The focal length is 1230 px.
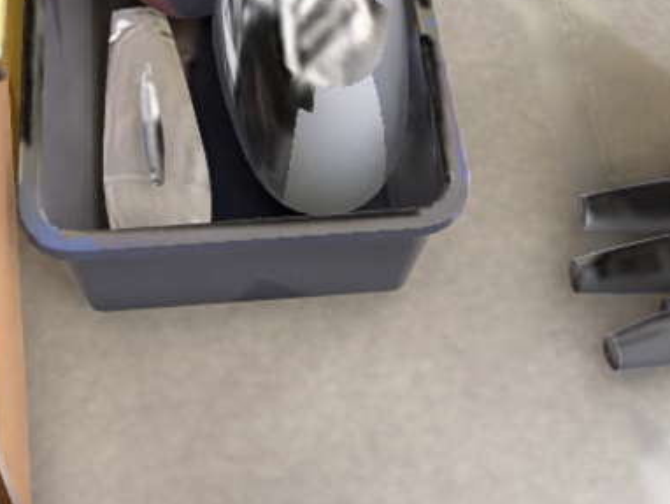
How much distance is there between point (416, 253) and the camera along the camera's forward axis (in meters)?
0.335

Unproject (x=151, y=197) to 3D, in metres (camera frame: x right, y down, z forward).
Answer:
(-0.054, -0.016, 0.359)

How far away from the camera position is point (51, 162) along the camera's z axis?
324 millimetres

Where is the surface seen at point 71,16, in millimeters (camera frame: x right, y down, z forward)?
(-81, -72, 374)

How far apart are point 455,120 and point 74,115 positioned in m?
0.114

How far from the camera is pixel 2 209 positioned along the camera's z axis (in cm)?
30.2

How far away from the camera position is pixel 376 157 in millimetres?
334

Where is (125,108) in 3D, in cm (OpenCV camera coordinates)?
(-6.5, -4.5, 37.7)

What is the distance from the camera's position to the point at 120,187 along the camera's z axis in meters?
0.361

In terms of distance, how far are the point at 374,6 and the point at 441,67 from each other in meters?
0.025

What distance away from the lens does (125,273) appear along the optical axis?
1.063 ft

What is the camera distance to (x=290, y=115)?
1.068ft

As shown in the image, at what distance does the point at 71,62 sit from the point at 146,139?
3.3 cm

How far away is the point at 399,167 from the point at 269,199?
0.041m

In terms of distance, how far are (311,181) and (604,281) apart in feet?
0.289

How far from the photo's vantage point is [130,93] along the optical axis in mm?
380

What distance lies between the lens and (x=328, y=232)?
0.305 m
